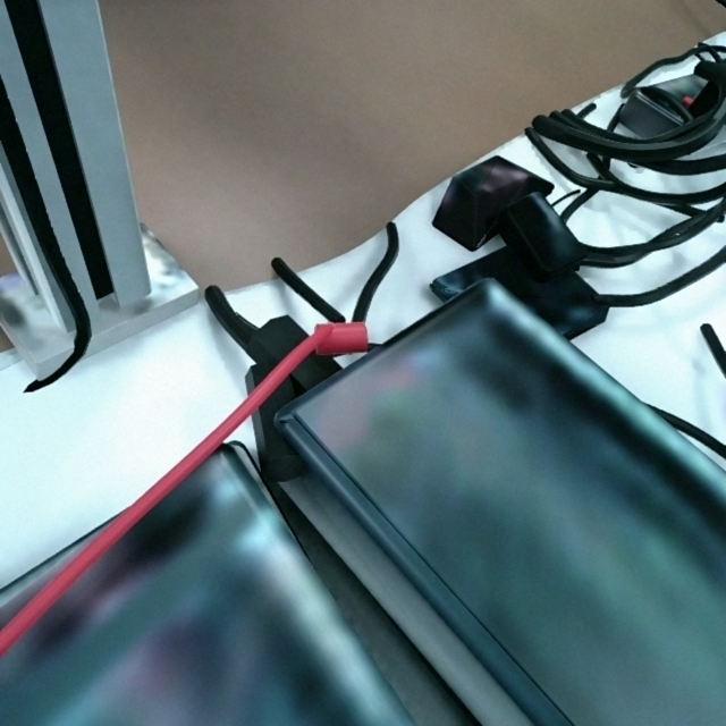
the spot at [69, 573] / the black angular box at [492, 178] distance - 11.9 in
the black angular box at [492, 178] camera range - 13.8 in
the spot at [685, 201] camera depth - 12.1 in
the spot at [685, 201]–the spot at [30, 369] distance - 12.9 in
